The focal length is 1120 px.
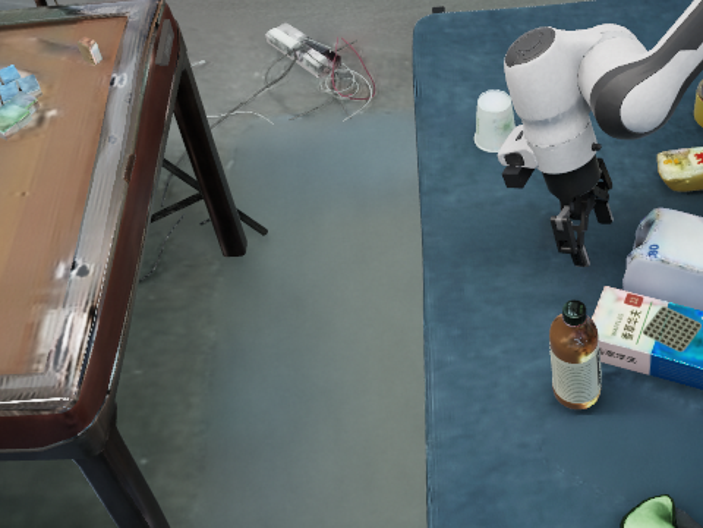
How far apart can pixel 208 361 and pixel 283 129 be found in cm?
78.1

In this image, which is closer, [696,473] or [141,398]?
[696,473]

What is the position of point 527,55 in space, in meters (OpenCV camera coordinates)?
(0.218, -0.257, 1.379)

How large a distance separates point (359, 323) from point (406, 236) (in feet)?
0.932

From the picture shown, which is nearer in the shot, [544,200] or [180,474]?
[544,200]

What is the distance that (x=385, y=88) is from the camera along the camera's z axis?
3.150 meters

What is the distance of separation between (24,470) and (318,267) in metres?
0.818

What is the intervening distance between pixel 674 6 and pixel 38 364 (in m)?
1.285

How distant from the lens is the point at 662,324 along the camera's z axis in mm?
1536

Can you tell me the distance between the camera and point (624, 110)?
1324 millimetres

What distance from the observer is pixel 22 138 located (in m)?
2.052

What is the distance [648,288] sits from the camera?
5.191 feet

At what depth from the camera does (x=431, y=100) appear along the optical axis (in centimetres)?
197.3

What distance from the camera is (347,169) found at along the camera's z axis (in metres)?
2.959

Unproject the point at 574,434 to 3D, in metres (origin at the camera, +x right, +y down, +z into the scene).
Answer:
(0.300, 0.229, 1.500)

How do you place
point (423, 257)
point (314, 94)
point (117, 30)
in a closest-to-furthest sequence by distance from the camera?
point (423, 257), point (117, 30), point (314, 94)

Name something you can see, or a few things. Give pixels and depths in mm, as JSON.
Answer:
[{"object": "brown tea bottle", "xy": [585, 379], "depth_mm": 1458}]

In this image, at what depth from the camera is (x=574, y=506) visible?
4.697 feet
